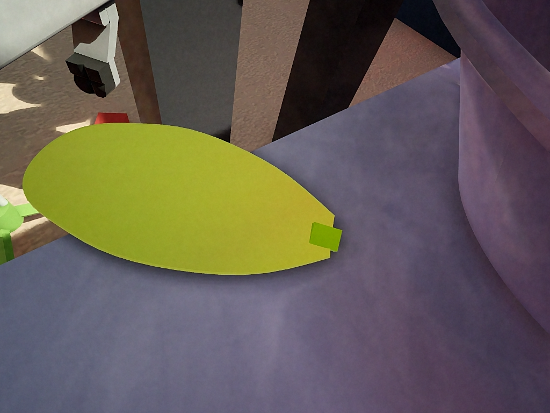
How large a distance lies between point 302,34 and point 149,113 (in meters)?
0.43

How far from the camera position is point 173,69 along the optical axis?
0.39 m

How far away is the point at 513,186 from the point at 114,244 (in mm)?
168

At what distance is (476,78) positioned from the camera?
11.2 cm

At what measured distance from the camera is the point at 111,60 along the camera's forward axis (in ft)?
0.48

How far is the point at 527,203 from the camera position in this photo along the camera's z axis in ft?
0.33

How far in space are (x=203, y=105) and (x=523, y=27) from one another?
417 mm

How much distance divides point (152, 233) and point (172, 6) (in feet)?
1.08

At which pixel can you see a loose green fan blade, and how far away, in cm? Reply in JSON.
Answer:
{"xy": [208, 211], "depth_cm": 14.6}

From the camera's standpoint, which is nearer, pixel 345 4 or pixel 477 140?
pixel 477 140

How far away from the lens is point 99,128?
15.6 cm

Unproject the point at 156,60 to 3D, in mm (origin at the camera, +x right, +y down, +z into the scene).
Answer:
(-161, -199, 364)

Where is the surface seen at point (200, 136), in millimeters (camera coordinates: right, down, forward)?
(-46, -43, 162)

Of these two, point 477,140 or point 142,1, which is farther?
point 142,1

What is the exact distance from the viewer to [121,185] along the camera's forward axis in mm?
144

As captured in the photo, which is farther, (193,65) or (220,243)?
(193,65)

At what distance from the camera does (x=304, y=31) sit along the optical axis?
653 millimetres

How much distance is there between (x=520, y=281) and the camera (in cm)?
13.4
